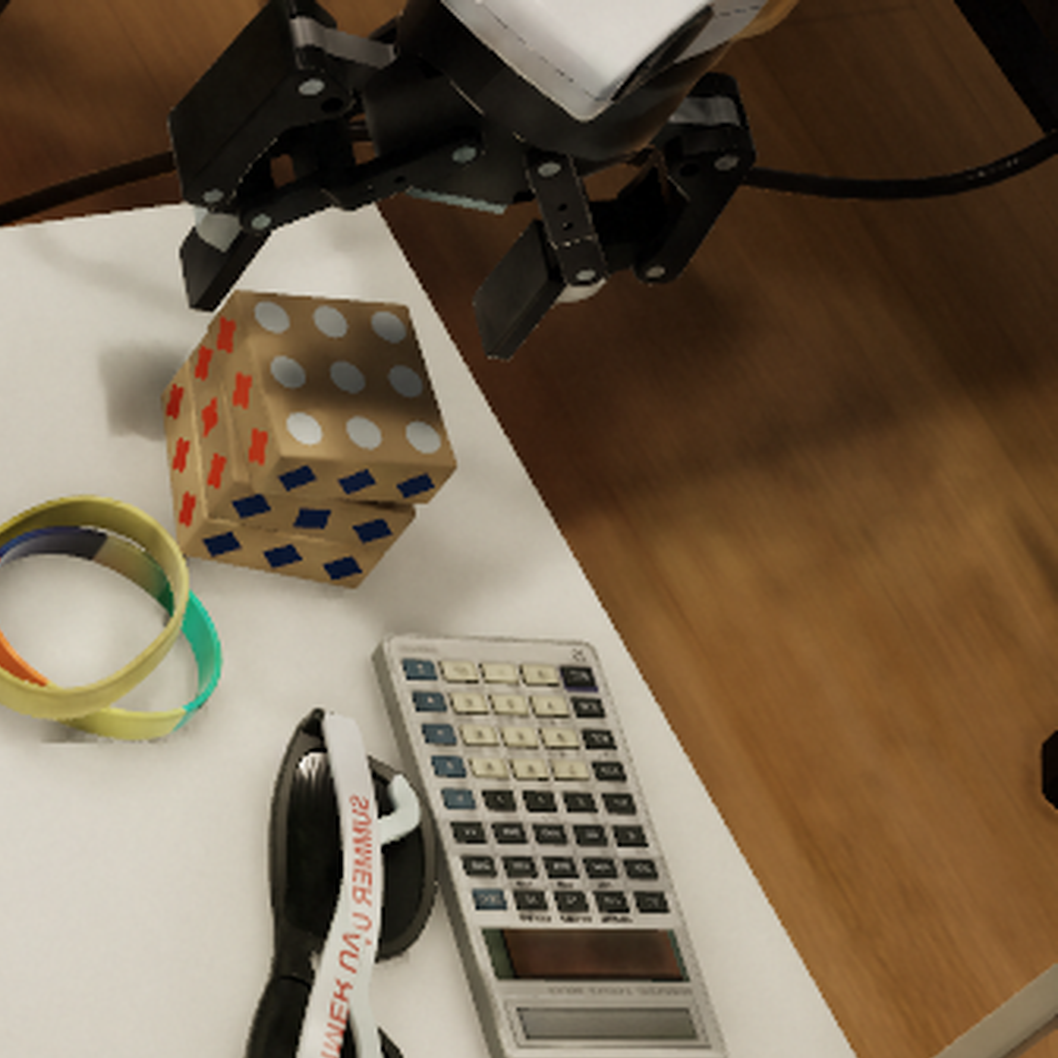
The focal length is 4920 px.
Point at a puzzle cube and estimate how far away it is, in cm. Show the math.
Location: (294, 417)
Endpoints: (296, 577), (320, 296)
Size in the image = sqrt((320 - 296)**2 + (577 - 296)**2) = 282 px
Real size ~ 7.8 cm
Distance from the camera = focal length * real size / size in the image = 4920 * 7.8 / 282 = 136.1 cm
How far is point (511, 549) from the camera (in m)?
1.411
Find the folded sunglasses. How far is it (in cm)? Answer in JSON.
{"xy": [307, 1053], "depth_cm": 123.9}
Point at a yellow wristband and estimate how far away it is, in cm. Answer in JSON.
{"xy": [58, 514], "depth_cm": 132.7}
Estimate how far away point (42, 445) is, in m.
1.357
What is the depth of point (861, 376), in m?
2.688
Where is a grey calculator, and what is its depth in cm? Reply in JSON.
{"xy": [502, 773], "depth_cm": 134.4}
